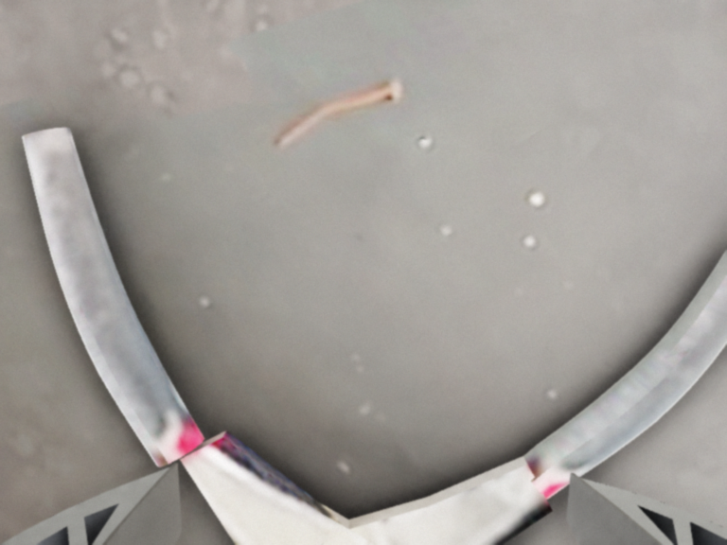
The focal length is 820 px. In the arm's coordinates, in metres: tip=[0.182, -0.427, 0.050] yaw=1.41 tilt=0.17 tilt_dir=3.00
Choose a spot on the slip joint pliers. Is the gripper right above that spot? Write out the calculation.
Slip joint pliers: at (607, 425)
Where the gripper would land: (374, 457)
Offset right in the image: about 0.049 m
Offset up in the image: about 0.012 m
Image right, in the arm's axes = (cos(yaw), sin(yaw)) = (cos(1.41), sin(1.41)) = (0.160, 0.987)
Image up, in the arm's axes = (-sin(yaw), cos(yaw)) = (-0.987, 0.160)
Move = offset right * image right + offset up * image up = 0.049 * (0.160, 0.987) + 0.012 * (-0.987, 0.160) = (-0.004, 0.050) m
Goal = tip + move = (0.182, -0.427) + (-0.004, 0.050) = (0.178, -0.377) m
Length of the move = sqrt((-0.004)^2 + 0.050^2) = 0.050 m
Lined up (within 0.02 m)? 0.050 >= 0.02, so no
